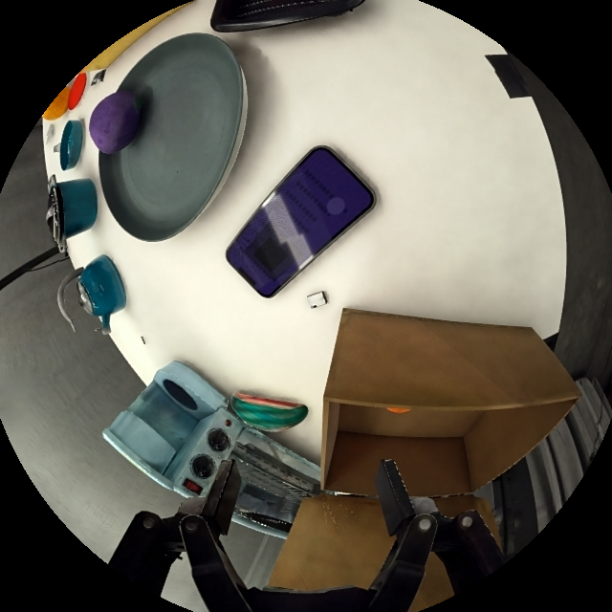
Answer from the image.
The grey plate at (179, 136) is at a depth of 17 centimeters.
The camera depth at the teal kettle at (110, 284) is 29 centimeters.
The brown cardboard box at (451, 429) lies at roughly 27 centimeters from the camera.
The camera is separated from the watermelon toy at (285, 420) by 30 centimeters.
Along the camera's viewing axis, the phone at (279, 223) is 19 centimeters out.
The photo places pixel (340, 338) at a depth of 18 centimeters.
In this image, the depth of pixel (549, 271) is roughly 13 centimeters.
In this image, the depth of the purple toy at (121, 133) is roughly 14 centimeters.
